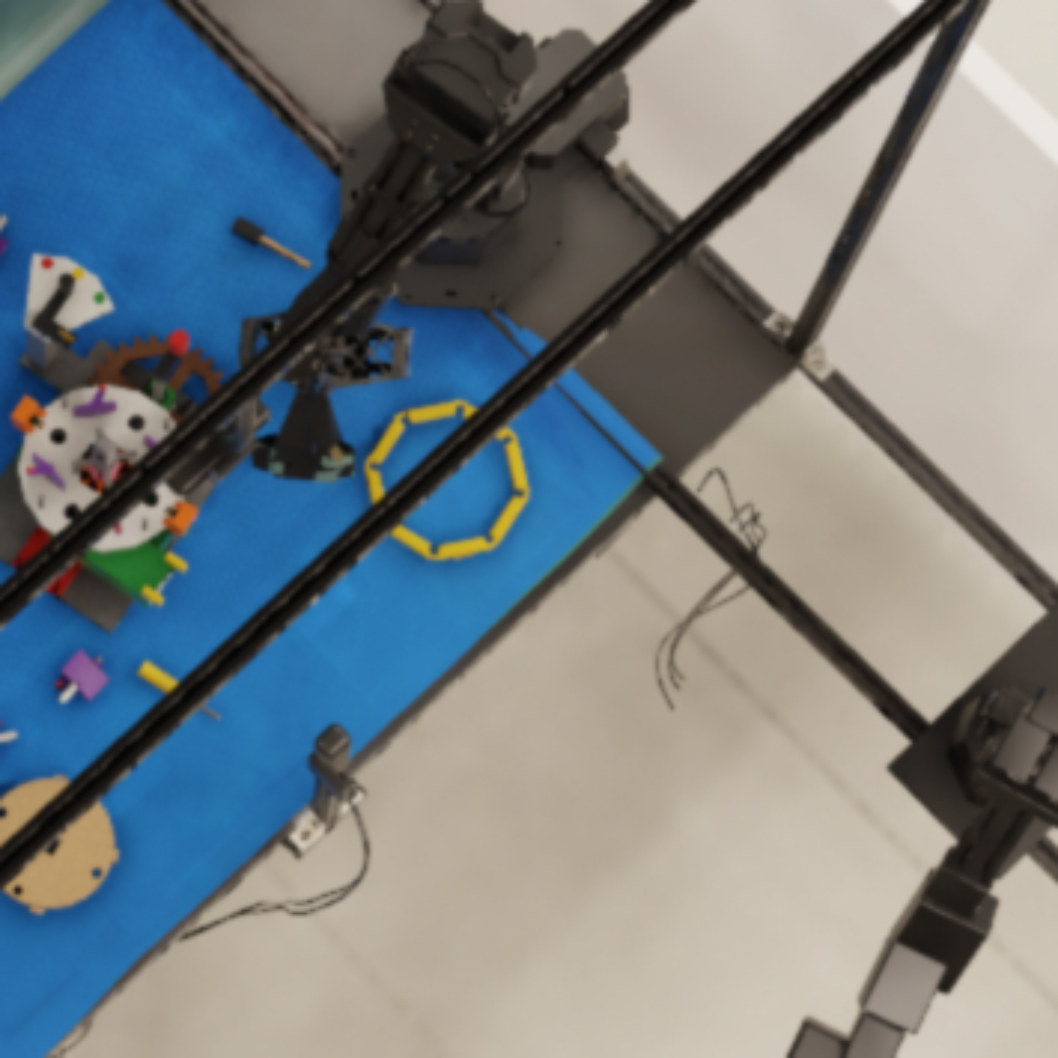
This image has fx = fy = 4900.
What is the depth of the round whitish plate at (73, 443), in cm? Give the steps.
Physical size ≈ 13.3 cm
Endpoints: (23, 489), (133, 390)
Size in the image = √((133 − 23)² + (489 − 390)²) = 148 px
Distance = focal length × physical size ÷ size in the image = 4900 × 13.3 ÷ 148 = 440.3 cm
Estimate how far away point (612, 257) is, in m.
4.50
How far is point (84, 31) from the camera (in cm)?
454.5
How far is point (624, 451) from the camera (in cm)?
442.7
